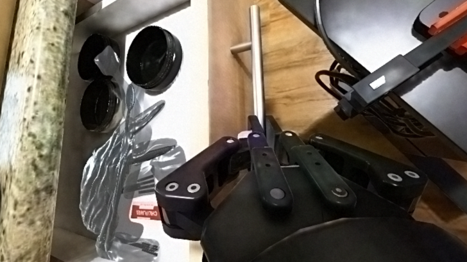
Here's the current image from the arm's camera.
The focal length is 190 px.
Query: how much sideways and how much vertical for the gripper to target the clear plastic bag @ <120, 170>
Measure in inches.
Result: 7.3 in to the left and 4.1 in down in the gripper frame.
Query: Give the lateral move that would center the gripper on the wrapped cutlery @ <124, 247>. Measure in inches.
Result: For the wrapped cutlery @ <124, 247>: 7.0 in to the left.
Query: how much further forward from fingertips to the clear plastic bag @ <120, 170>
Measure in inches.
Result: That'd be 3.2 in.
Query: What is the black lid @ <160, 63>'s position relative to the fingertips, in the tool frame (inches)?
Result: 5.2 in to the left, 1.5 in up and 6.3 in forward from the fingertips.
Query: image from the wrist: is it up or down to get on the wrapped cutlery @ <124, 247>
Result: Down in the wrist-cam view.
